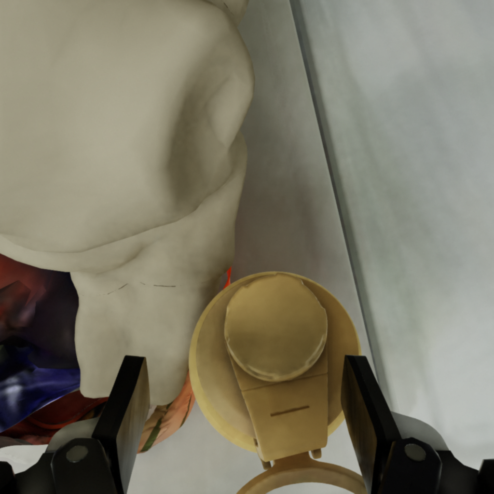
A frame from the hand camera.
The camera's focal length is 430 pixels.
- pixel (311, 368) lateral side vs the fingertips: right
- forward reach from the fingertips to pixel (181, 286) (inches): 3
- required lateral move for pixel (181, 286): left
